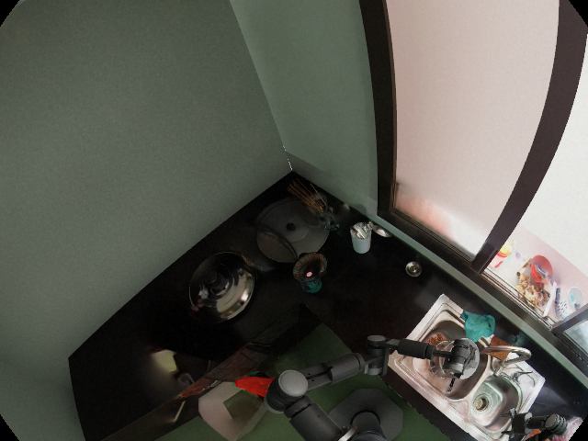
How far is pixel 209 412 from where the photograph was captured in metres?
1.239

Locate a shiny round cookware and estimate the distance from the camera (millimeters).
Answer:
[234,273], 1358 millimeters

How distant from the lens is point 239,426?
1152mm

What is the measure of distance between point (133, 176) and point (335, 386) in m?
1.955

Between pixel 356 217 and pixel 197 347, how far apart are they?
122.8cm

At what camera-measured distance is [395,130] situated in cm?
78.0

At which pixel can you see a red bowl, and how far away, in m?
[542,267], 0.702 m

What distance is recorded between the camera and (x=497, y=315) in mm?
845

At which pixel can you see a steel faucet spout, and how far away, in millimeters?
[514,349], 496 millimeters

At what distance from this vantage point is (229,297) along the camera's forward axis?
1277 mm

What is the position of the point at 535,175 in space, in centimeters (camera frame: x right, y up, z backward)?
(64.5, 12.2, -41.1)

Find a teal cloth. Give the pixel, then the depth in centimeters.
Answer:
(481, 328), 82.6 centimeters

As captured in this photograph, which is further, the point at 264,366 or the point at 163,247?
the point at 264,366

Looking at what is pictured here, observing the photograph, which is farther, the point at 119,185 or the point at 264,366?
the point at 264,366

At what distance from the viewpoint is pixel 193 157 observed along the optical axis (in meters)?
1.349

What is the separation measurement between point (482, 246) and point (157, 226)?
1.749 meters

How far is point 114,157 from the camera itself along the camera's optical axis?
102.9cm

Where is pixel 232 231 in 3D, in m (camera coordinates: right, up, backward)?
(-0.428, -0.080, -1.661)

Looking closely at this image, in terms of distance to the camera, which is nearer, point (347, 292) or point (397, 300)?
point (397, 300)

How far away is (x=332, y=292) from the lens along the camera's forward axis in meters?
1.208

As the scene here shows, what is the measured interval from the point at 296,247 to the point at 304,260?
0.400 metres
